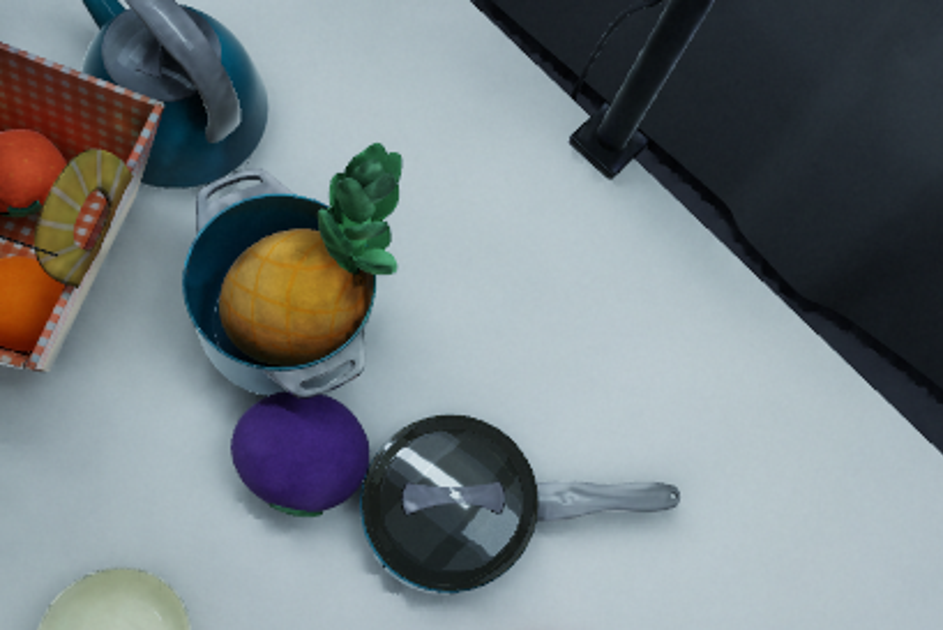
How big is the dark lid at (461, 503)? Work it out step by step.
True span ≈ 11.1 cm
Opposite edges: (362, 503), (538, 503)
Span in the image = 538 − 362 = 176 px
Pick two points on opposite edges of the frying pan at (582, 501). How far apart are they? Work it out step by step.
True span ≈ 9.6 cm
Opposite edges: (539, 500), (680, 500)
Span in the image = 680 − 539 = 141 px
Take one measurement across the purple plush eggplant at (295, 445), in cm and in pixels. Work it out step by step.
True span ≈ 8.1 cm
Opposite edges: (261, 399), (340, 504)
Span in the image = √((340 − 261)² + (504 − 399)²) = 131 px
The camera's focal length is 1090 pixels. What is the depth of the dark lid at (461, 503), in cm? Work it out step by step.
Depth = focal length × true span / span in the image = 1090 × 11.1 / 176 = 68.7 cm
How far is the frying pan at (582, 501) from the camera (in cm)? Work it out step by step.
Depth = focal length × true span / span in the image = 1090 × 9.6 / 141 = 74.2 cm
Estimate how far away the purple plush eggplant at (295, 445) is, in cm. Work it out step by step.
Depth = focal length × true span / span in the image = 1090 × 8.1 / 131 = 67.4 cm
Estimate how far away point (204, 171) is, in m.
0.735
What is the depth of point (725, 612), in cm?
74.2
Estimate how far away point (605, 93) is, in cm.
166.6
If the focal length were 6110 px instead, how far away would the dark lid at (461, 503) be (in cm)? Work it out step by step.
Depth = focal length × true span / span in the image = 6110 × 11.1 / 176 = 385.3 cm
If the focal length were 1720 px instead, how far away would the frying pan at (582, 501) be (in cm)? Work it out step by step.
Depth = focal length × true span / span in the image = 1720 × 9.6 / 141 = 117.1 cm
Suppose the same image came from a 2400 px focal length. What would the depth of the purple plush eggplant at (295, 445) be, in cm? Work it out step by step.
Depth = focal length × true span / span in the image = 2400 × 8.1 / 131 = 148.4 cm
